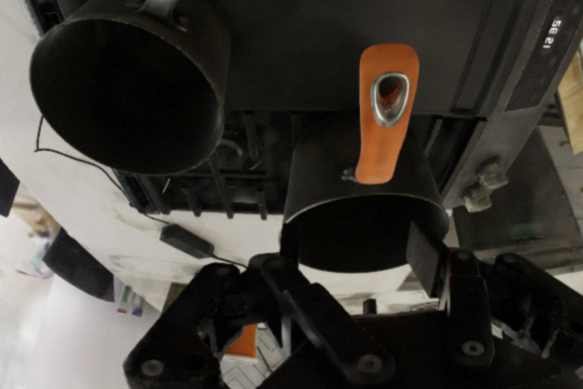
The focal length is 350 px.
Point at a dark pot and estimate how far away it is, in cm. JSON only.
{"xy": [350, 190], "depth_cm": 31.1}
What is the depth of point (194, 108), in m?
0.348
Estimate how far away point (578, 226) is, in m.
1.099
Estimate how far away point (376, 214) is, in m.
0.478
